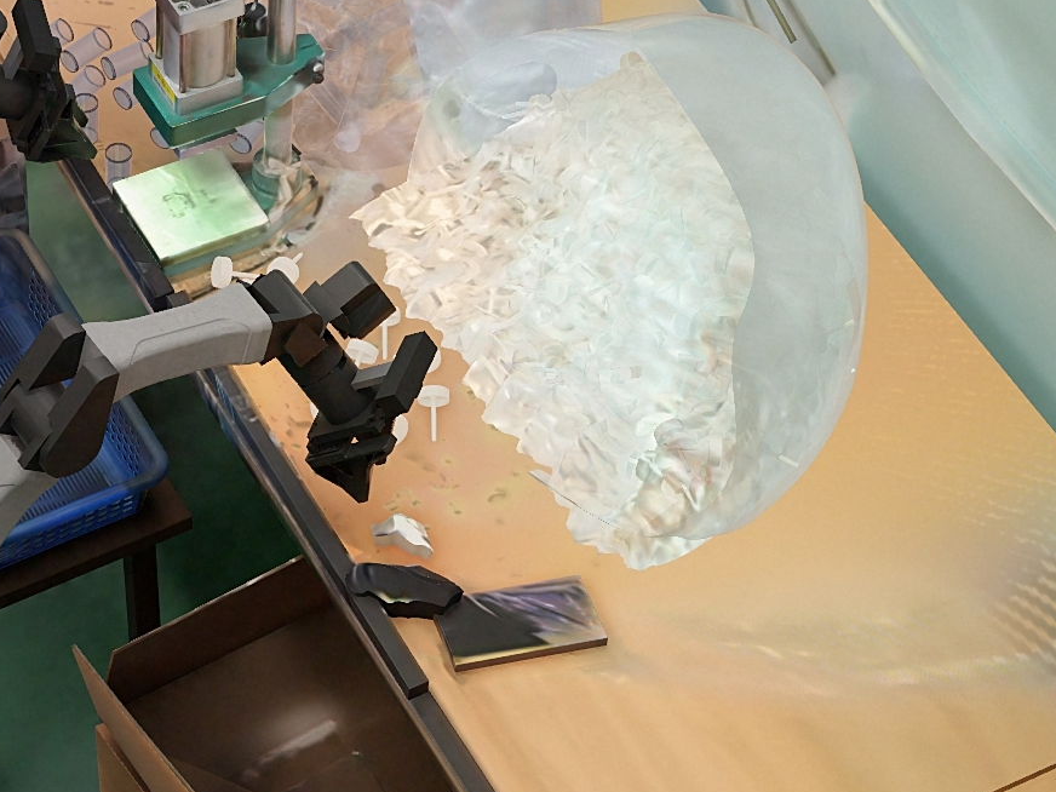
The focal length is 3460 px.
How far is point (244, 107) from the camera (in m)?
3.632
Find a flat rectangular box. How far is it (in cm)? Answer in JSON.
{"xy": [570, 624], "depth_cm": 347.0}
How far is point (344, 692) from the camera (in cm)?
370.3
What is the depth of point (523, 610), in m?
3.477
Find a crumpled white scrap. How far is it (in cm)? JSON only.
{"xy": [395, 533], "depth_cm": 352.2}
